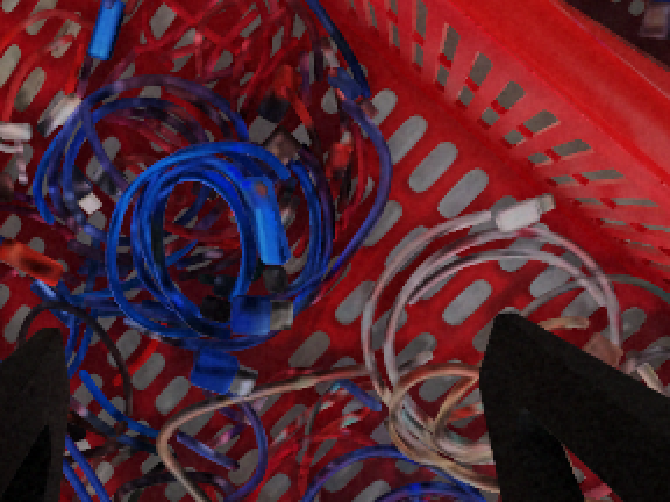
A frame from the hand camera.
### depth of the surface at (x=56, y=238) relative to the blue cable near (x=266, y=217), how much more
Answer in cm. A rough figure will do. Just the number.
8

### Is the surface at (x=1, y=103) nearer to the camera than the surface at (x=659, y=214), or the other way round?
surface at (x=659, y=214)

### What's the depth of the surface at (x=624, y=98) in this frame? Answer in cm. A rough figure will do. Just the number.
15

